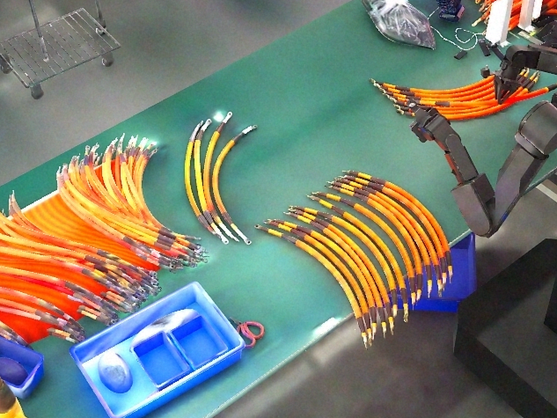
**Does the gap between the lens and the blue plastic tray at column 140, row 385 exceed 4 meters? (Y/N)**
N

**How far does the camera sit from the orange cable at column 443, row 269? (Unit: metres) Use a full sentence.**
The depth of the orange cable at column 443, row 269 is 3.07 meters.

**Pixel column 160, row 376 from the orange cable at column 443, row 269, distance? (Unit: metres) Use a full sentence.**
The Euclidean distance from pixel column 160, row 376 to the orange cable at column 443, row 269 measures 0.93 meters.

